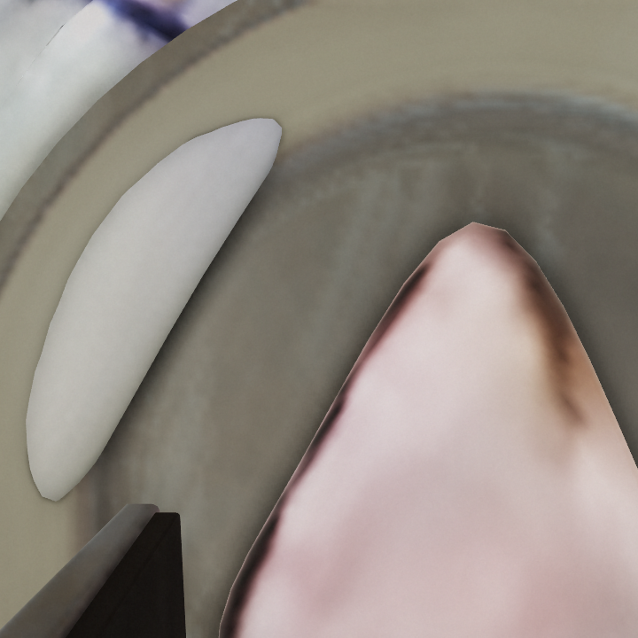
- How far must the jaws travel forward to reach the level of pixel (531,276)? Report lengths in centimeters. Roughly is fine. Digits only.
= 7
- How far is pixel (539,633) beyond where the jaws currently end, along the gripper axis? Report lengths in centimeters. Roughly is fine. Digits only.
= 4
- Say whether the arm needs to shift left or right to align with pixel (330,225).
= left
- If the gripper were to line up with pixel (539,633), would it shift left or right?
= right
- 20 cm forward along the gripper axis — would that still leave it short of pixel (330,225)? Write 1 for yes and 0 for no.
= 0
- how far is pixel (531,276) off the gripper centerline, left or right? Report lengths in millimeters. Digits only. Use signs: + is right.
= 19
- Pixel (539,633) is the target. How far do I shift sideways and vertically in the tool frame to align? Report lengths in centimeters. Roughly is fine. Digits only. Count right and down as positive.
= 2, 3
